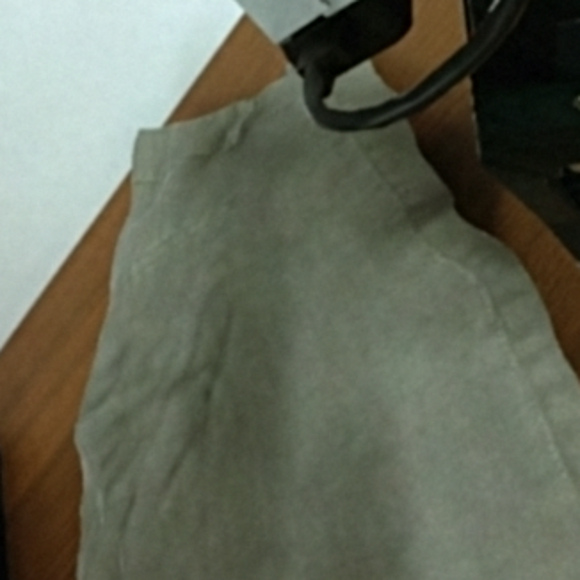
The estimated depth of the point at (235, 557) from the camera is 258mm.
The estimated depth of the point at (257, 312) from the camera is 289mm.
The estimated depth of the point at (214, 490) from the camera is 272mm.
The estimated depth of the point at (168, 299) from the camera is 331mm.
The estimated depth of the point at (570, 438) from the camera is 208mm.
